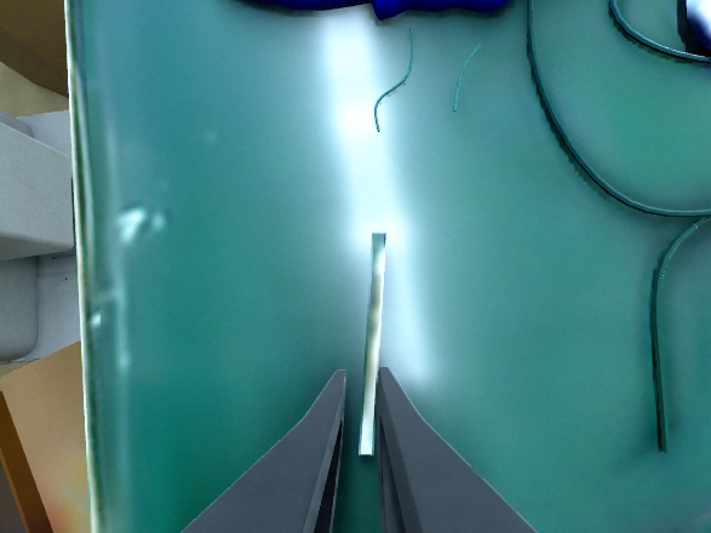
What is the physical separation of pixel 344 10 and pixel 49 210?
1.921 feet

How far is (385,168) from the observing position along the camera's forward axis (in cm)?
12.3

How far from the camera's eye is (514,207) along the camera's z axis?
119 mm

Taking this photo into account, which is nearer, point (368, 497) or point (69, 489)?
point (368, 497)

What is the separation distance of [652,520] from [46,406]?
2.188ft

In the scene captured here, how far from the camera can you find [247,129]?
0.127 metres

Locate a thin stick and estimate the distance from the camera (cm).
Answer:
[371, 337], 11.0 cm

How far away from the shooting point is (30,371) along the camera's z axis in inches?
18.70

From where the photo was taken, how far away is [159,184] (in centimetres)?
12.6

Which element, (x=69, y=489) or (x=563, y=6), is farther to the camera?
(x=69, y=489)

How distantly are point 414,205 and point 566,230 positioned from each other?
0.059 m

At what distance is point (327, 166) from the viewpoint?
124 mm

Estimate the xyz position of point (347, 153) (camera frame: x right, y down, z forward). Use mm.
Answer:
(-3, -45, 125)

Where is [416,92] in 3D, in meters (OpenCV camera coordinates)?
(0.025, -0.071, 0.127)

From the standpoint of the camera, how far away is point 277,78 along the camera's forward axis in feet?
0.425

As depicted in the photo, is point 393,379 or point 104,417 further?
point 104,417

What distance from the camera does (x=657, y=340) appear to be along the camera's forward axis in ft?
0.358
